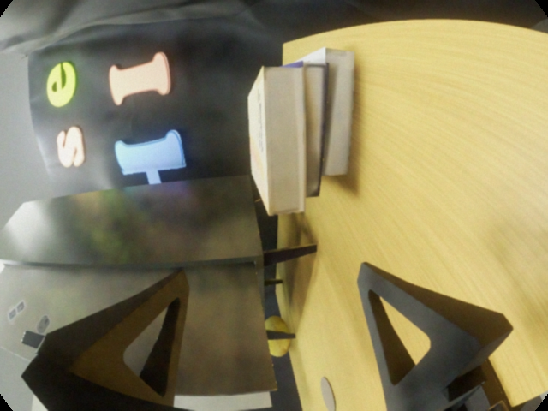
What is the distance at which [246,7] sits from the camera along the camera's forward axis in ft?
1.857

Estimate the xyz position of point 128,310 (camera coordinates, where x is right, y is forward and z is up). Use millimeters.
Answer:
(-47, 59, -34)

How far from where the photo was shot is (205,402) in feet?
1.767

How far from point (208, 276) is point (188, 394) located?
22.6 centimetres

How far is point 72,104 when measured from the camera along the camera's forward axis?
72.5 centimetres

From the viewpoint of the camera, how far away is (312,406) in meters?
0.557

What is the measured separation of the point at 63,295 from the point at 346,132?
0.619 metres

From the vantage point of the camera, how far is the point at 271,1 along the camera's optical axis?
52.9cm

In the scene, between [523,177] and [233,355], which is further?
[233,355]

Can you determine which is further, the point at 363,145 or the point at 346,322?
the point at 346,322

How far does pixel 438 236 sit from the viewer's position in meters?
0.152

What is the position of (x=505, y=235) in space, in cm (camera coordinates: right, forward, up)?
(14.3, 8.9, -1.9)

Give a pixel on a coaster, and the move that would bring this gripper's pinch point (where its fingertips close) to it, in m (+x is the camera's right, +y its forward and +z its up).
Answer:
[331, 401], offset (0.134, 0.272, -0.416)

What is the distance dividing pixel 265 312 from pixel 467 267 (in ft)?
4.593

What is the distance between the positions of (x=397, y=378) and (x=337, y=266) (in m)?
0.308

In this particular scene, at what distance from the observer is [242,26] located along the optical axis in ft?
2.099

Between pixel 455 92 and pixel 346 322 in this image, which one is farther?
pixel 346 322

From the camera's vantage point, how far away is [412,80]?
155mm
